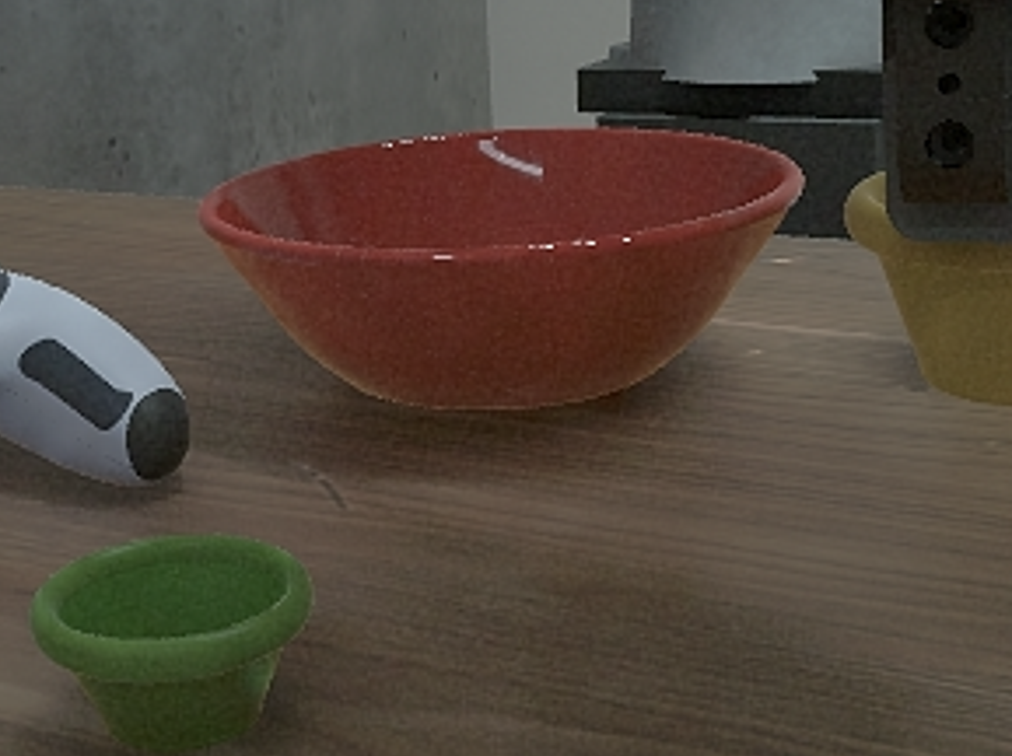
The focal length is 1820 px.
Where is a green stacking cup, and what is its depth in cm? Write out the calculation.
Pixel: (215, 652)
Edge pixels: (39, 644), (283, 644)
Apparent size = 283 - 39 = 244 px
Physical size: about 4.2 cm
Depth = focal length * physical size / apparent size = 1820 * 4.2 / 244 = 31.3 cm
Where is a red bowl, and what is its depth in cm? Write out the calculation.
Pixel: (565, 253)
Edge pixels: (235, 269), (748, 269)
Apparent size = 748 - 235 = 513 px
Physical size: about 13.0 cm
Depth = focal length * physical size / apparent size = 1820 * 13.0 / 513 = 46.1 cm
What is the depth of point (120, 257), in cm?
69.6
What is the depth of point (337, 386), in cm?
51.6
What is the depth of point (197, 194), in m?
1.36
